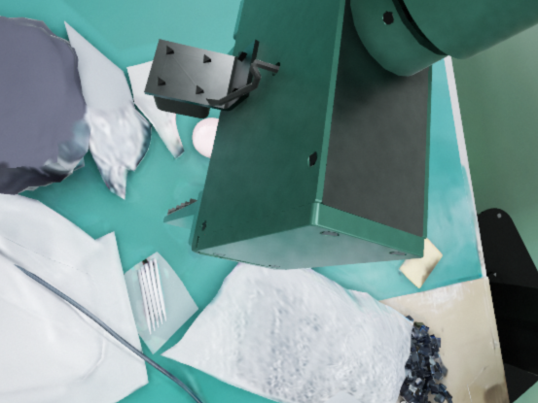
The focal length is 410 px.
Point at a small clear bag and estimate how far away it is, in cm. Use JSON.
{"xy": [165, 307], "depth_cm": 48.8}
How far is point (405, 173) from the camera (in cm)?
12.8
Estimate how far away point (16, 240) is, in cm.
44.0
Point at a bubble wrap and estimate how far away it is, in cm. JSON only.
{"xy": [287, 329], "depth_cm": 49.0}
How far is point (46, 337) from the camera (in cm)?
43.0
